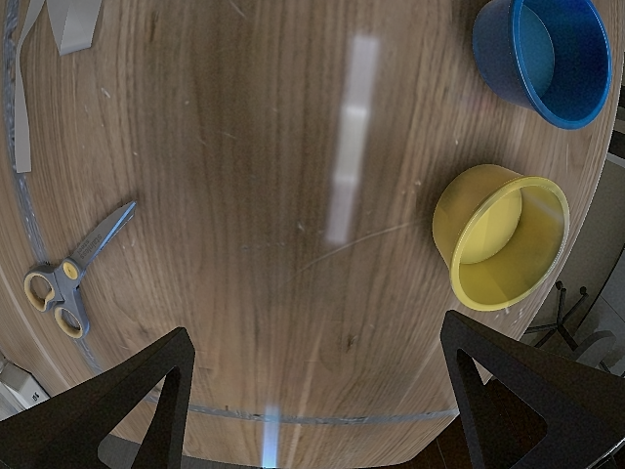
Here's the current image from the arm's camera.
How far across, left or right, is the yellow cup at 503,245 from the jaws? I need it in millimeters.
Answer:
136 mm right
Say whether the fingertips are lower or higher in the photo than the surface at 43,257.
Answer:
Lower
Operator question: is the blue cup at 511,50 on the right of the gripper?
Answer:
Yes
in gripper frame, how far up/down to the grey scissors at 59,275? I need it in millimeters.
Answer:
28 mm down
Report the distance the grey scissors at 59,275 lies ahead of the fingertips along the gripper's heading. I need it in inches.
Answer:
2.8 in
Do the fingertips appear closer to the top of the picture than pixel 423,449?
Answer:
Yes
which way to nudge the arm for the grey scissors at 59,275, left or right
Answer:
Left
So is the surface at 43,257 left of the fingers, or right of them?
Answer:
Left
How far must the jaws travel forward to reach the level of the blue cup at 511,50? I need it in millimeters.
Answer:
33 mm
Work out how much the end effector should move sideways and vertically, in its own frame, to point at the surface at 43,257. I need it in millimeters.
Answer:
233 mm left and 20 mm down
